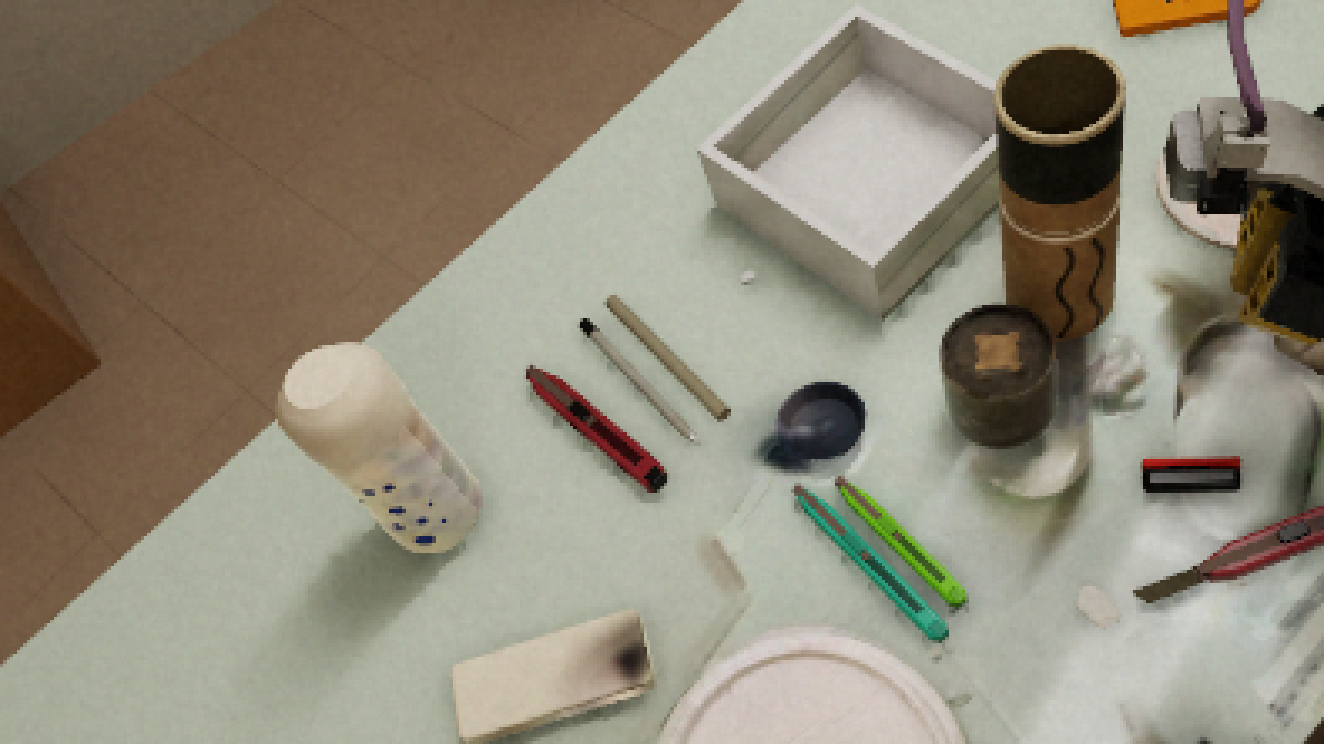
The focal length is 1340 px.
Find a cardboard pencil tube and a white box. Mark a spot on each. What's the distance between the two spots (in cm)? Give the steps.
Cardboard pencil tube: pixel (1070, 165), depth ≈ 69.8 cm
White box: pixel (903, 149), depth ≈ 93.1 cm
Gap in the image plane ≈ 8.3 cm
Depth gap = 93.1 − 69.8 = 23.3 cm
Distance = √(gap in the image plane² + depth gap²) = √(8.3² + 23.3²) = 24.7 cm
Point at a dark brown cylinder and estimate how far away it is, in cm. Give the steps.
Position in the image: (1013, 353)
Opposite edges: (994, 304), (1002, 448)
Size in the image = √((1002 − 994)² + (448 − 304)²) = 144 px
Physical size ≈ 8.6 cm
Depth = focal length × physical size / size in the image = 1340 × 8.6 / 144 = 80.0 cm
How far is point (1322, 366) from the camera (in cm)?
78.8
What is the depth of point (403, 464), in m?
0.776
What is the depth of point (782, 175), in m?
0.943
